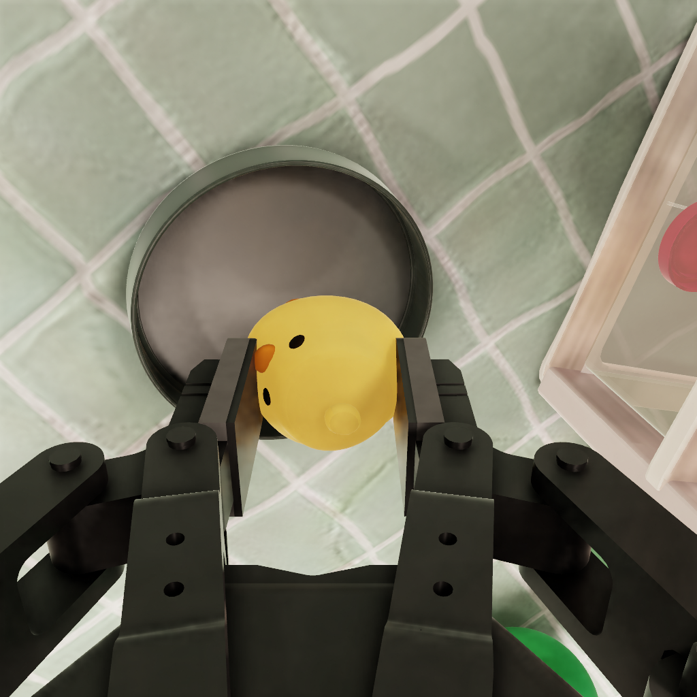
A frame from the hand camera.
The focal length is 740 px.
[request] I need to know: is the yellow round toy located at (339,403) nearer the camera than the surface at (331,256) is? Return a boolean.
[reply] true
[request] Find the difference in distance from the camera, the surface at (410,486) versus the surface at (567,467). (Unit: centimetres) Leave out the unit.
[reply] 2.1
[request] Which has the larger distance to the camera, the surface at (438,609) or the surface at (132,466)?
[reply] surface at (132,466)
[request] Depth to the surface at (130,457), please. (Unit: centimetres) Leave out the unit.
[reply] 13.1
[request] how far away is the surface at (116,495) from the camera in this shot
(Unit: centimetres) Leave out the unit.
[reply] 12.2
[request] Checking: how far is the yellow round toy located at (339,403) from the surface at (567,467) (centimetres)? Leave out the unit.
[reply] 5.0
